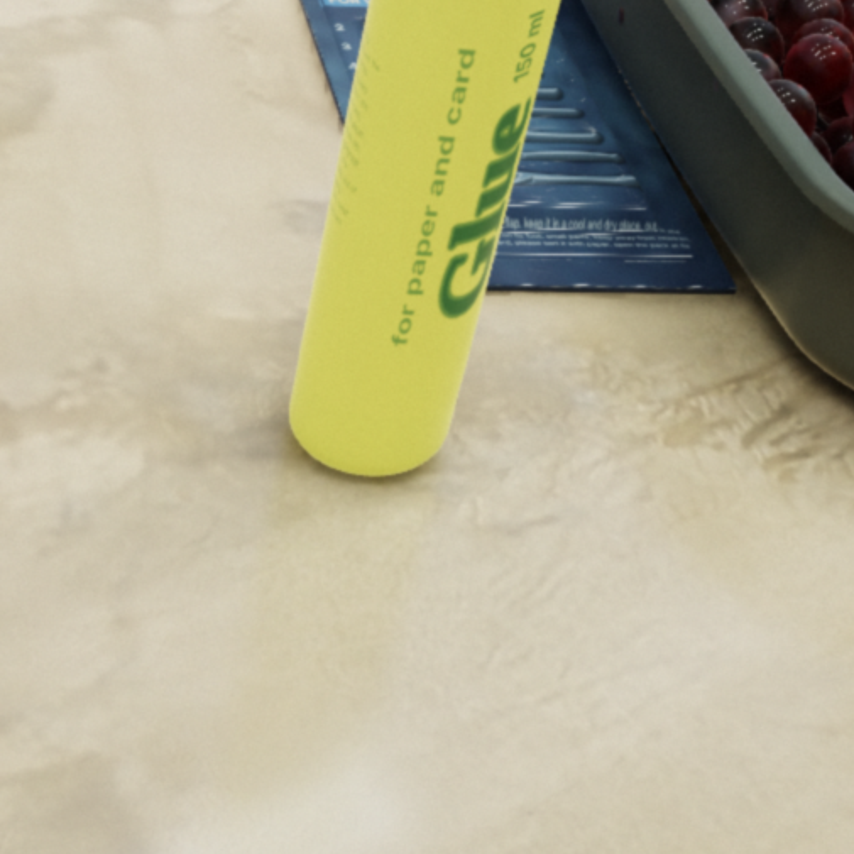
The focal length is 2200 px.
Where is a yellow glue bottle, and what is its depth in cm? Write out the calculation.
Position in the image: (403, 339)
Edges: (343, 128), (517, 164)
Span in the image = sqrt((517 - 343)^2 + (164 - 128)^2) = 178 px
Actual span: about 4.1 cm
Distance = focal length * actual span / span in the image = 2200 * 4.1 / 178 = 50.7 cm
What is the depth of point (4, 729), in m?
0.48
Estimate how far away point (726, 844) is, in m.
0.48
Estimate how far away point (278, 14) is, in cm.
74.0
